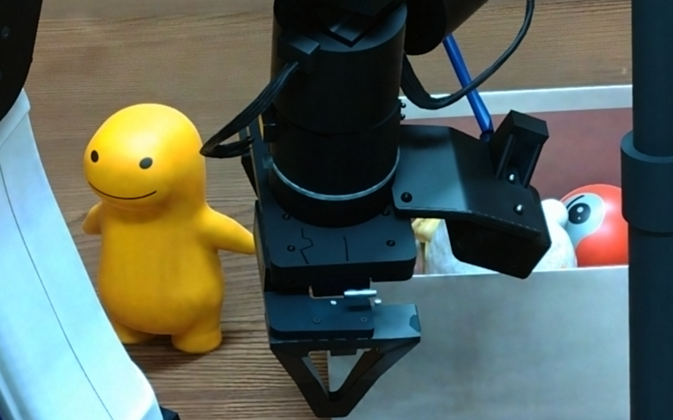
Going straight from the orange dinosaur toy at (138, 276) to the spot at (232, 359) covers 0.2 ft.
In this image, the depth of the orange dinosaur toy at (138, 276) is roughly 5.9 ft.
From where the picture was taken, the spot at (29, 159) is about 4.3 ft away.
